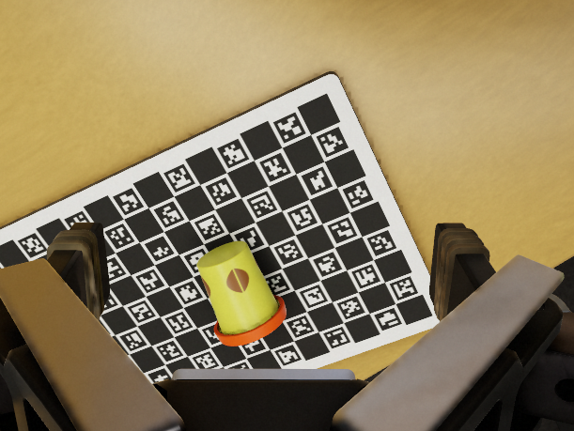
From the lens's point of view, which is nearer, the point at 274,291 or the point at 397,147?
the point at 397,147

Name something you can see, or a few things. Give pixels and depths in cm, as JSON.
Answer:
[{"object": "yellow tub", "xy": [242, 302], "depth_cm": 40.1}]

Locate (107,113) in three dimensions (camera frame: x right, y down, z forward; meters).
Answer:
(-0.115, -0.065, 0.395)

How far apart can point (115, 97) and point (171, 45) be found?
1.99 inches

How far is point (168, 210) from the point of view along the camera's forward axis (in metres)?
0.418

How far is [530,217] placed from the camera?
16.43 inches

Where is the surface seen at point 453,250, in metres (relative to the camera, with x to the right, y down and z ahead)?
(0.038, 0.008, 0.142)

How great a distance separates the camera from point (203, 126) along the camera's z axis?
1.302ft

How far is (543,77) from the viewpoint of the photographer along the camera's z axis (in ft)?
1.227

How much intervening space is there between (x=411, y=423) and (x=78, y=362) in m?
0.046

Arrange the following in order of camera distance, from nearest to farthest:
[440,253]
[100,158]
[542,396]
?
[542,396] → [440,253] → [100,158]

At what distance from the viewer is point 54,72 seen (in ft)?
1.261

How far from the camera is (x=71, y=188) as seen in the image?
0.421 m

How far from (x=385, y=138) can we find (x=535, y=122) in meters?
0.092

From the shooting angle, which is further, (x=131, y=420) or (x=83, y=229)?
(x=83, y=229)

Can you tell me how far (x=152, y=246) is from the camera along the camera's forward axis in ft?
1.414

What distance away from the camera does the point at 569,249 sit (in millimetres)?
427

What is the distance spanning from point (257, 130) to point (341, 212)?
0.079 m
